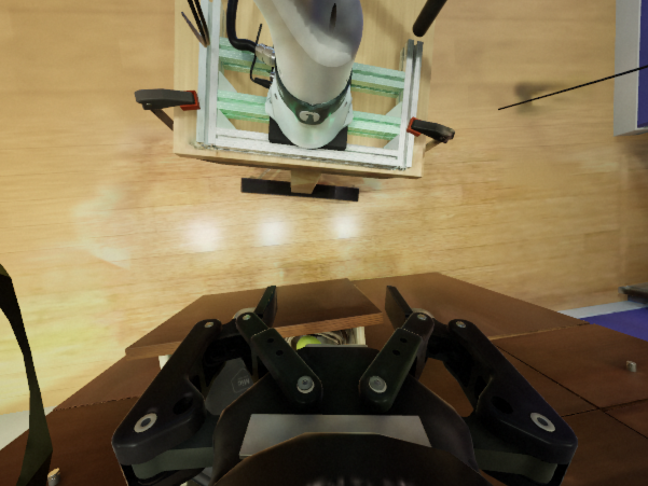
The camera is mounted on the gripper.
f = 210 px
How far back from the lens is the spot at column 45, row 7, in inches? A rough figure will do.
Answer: 39in
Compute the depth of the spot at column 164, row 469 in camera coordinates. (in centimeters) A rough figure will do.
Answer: 7cm
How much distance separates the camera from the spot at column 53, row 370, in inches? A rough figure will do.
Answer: 44in
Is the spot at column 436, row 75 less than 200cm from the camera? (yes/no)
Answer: yes
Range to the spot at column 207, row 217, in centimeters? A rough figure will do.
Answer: 116cm
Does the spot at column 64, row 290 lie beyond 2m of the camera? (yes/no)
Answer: no
